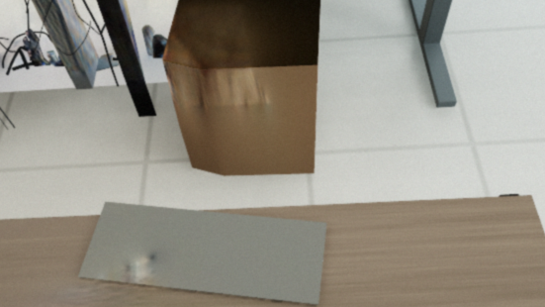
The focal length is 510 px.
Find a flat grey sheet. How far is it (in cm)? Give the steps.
Pixel: (189, 250)
Endpoints: (92, 238), (322, 263)
Span in the image = √((322 - 92)² + (263 - 238)²) = 231 px
Real span ≈ 19.9 cm
Depth = focal length · real span / span in the image = 510 · 19.9 / 231 = 43.9 cm
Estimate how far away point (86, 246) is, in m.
0.441
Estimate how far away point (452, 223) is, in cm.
43.2
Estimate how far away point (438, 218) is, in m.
0.435
